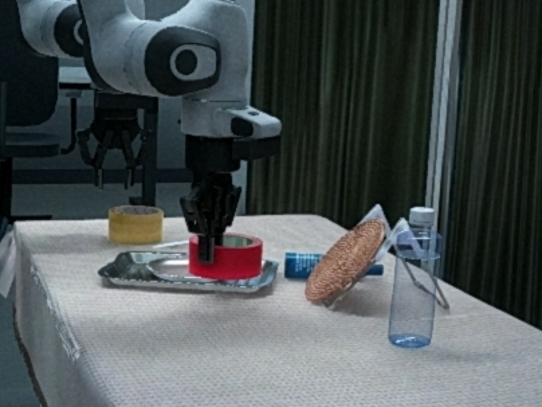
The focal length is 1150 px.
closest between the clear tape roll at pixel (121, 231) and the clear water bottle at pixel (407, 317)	the clear water bottle
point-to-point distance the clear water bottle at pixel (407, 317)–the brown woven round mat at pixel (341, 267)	0.2 m
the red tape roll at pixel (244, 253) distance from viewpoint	1.6 m
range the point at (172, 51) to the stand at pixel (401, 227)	0.4 m
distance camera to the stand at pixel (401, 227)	1.6 m
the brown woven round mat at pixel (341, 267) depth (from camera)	1.6 m
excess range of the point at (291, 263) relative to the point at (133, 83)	0.3 m
